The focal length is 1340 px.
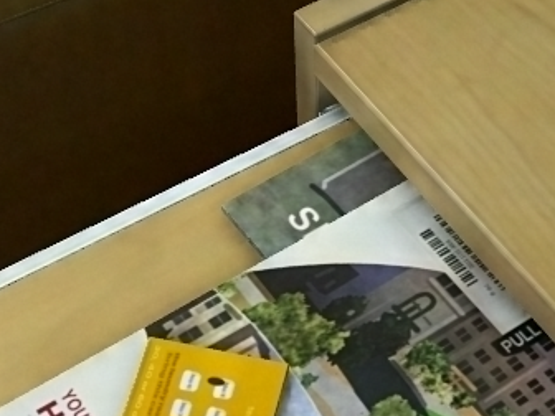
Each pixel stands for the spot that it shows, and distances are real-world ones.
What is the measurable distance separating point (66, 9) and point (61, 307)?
170mm

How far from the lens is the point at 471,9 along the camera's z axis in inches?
21.57

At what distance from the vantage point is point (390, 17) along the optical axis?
1.793 feet

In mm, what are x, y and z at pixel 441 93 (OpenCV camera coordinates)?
(63, -44, 519)

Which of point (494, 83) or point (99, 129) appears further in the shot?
point (99, 129)

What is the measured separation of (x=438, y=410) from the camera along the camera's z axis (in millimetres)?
467

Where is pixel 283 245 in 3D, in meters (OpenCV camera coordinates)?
(0.002, 0.014, 0.516)

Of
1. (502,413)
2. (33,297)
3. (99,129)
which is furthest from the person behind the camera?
(99,129)

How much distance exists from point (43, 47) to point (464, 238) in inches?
9.31

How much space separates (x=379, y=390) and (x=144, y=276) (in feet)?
0.339

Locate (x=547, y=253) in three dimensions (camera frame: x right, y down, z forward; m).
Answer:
(0.095, 0.016, 0.470)

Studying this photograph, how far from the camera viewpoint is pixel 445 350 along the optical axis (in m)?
0.481

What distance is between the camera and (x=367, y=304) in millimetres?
494

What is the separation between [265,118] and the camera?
744 mm

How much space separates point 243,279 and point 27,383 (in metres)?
0.088

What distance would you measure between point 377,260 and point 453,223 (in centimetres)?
3.2

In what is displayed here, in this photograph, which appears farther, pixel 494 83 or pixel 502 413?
pixel 494 83

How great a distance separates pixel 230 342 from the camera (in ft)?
1.600

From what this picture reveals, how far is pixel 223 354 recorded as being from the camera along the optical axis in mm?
480

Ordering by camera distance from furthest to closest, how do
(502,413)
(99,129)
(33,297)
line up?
(99,129) > (33,297) > (502,413)

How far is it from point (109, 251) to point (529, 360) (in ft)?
0.544

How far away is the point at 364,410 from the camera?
468 millimetres
